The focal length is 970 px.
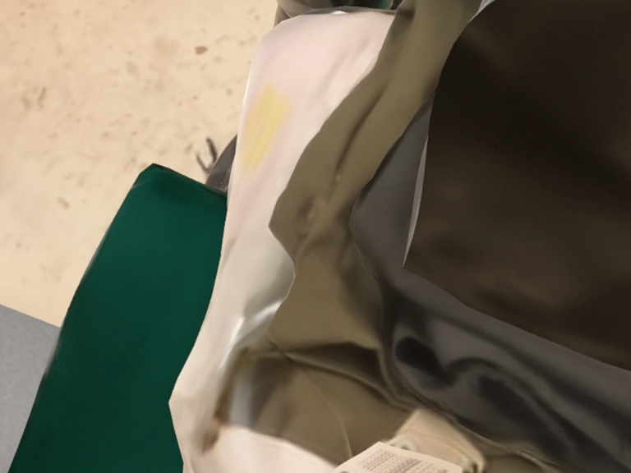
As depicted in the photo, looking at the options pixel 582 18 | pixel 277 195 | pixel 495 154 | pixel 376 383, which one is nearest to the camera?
pixel 582 18

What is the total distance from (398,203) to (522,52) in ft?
0.434

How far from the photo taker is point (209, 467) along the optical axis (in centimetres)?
39.1

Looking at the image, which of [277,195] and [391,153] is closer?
[391,153]

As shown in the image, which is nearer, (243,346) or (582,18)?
(582,18)

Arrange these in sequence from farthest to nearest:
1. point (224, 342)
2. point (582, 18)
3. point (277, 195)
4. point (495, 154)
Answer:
point (277, 195) → point (224, 342) → point (495, 154) → point (582, 18)

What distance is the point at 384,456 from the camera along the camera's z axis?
0.365 meters

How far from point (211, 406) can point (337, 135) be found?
0.134 m

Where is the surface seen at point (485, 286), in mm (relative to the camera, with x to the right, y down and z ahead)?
(62, 18, 356)

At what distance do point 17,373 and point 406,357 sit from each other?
804 mm

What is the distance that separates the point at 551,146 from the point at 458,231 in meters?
0.058

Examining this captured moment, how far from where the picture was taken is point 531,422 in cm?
36.7

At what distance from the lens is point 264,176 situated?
1.545ft

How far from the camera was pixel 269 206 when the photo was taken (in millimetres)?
460

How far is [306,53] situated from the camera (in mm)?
488

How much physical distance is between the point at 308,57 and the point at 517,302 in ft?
0.623

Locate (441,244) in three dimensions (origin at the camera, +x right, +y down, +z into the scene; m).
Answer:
(0.045, 0.003, 0.349)

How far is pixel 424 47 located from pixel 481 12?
0.181 meters

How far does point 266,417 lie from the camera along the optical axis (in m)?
0.383

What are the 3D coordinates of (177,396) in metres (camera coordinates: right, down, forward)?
(-0.062, 0.071, 0.433)

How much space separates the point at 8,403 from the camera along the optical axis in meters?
1.070

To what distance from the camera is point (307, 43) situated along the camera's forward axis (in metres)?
0.496

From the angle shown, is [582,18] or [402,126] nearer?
[582,18]
